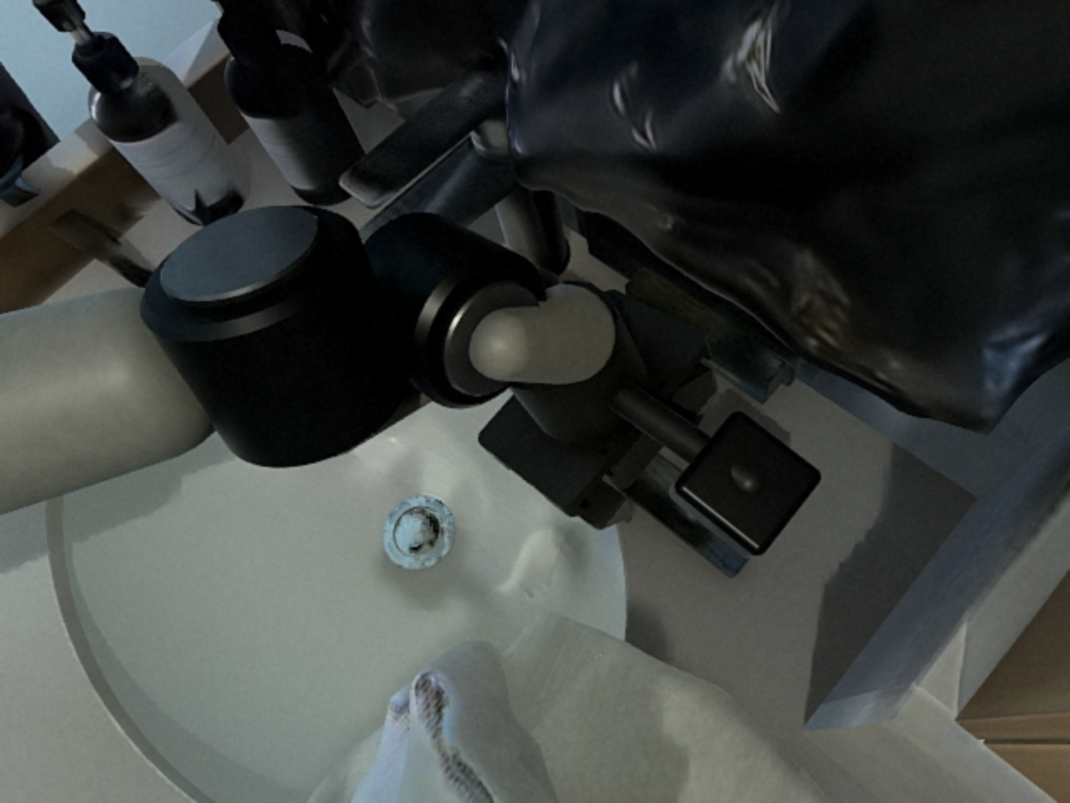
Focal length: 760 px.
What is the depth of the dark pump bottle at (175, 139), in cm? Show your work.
Actual size ~ 5.9 cm
Endpoints: (137, 168), (207, 116)
Size in the image = sqrt((207 - 137)**2 + (168 - 116)**2) = 87 px
Depth = focal length * actual size / size in the image = 760 * 5.9 / 87 = 51.5 cm
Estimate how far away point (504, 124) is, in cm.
37.5
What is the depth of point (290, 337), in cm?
19.8
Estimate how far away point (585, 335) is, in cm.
27.6
